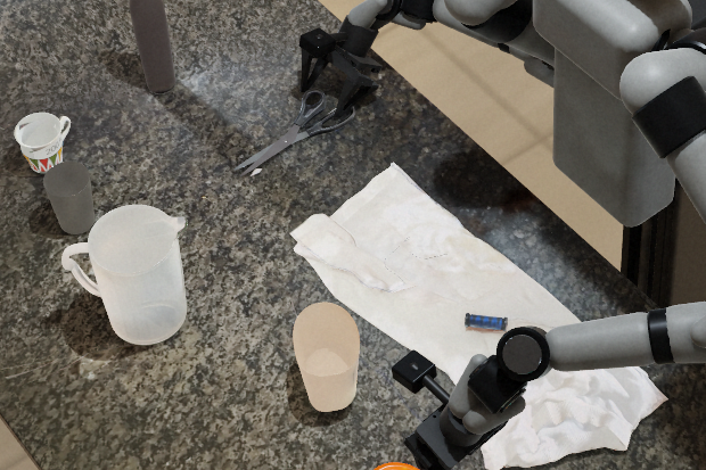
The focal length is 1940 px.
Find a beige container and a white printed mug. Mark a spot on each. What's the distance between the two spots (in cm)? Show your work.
Beige container: at (328, 340), depth: about 271.6 cm
White printed mug: at (48, 145), depth: about 294.1 cm
Gap across the image: about 49.4 cm
Depth gap = 294.1 - 271.6 = 22.5 cm
Distance = sqrt(gap across the image^2 + depth gap^2) = sqrt(49.4^2 + 22.5^2) = 54.3 cm
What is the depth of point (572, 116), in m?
2.59
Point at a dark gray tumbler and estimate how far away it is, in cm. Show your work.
Location: (66, 184)
Edges: (64, 161), (73, 234)
Apparent size = sqrt((73 - 64)^2 + (234 - 161)^2) = 74 px
Real size: about 11.4 cm
Distance from the camera = focal length * real size / apparent size = 1940 * 11.4 / 74 = 298.9 cm
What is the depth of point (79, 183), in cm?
291.0
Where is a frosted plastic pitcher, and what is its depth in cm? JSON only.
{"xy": [142, 242], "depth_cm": 276.8}
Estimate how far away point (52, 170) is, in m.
2.88
